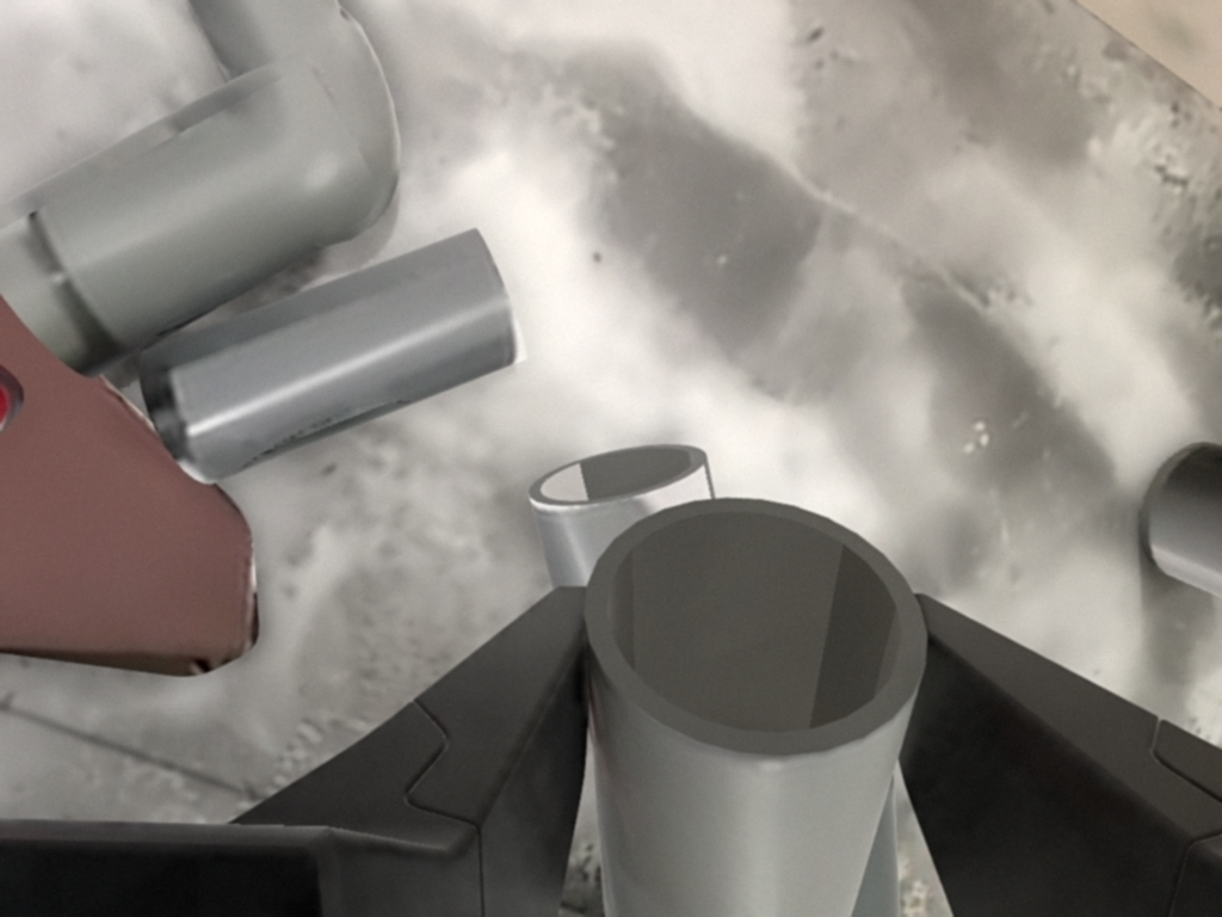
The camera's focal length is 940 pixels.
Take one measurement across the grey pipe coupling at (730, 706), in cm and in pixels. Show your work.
Real span ~ 3.1 cm
Edge pixels: (591, 706), (912, 706)
Span in the image = 912 - 591 = 321 px
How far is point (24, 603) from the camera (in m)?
0.167
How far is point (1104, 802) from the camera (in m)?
0.065
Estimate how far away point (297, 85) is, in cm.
13.8
